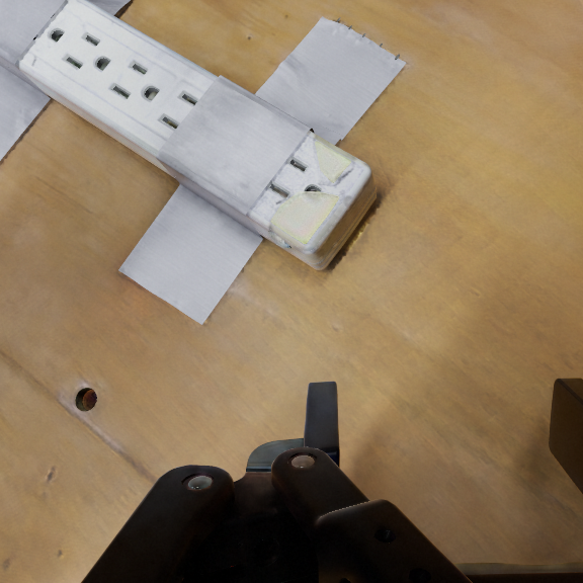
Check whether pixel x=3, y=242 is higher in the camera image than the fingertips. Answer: yes
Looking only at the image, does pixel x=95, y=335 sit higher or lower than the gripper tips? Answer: higher
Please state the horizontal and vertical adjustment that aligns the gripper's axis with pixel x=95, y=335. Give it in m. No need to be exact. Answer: left: 0.13m and down: 0.01m
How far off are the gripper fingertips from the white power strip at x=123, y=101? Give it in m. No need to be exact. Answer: 0.18m
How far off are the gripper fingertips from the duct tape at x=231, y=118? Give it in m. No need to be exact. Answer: 0.14m
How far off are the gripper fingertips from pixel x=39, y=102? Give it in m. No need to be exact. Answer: 0.24m
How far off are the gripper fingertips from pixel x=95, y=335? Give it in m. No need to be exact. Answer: 0.16m
